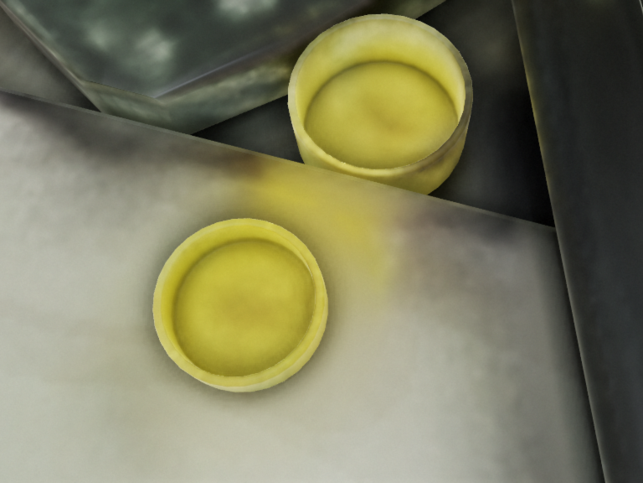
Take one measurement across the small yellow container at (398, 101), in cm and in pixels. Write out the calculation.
Real span ≈ 3.5 cm
Opposite edges: (291, 74), (469, 119)
Span in the image = √((469 − 291)² + (119 − 74)²) = 184 px
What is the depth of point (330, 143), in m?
0.148
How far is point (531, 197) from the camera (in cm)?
14.4
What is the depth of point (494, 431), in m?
0.113
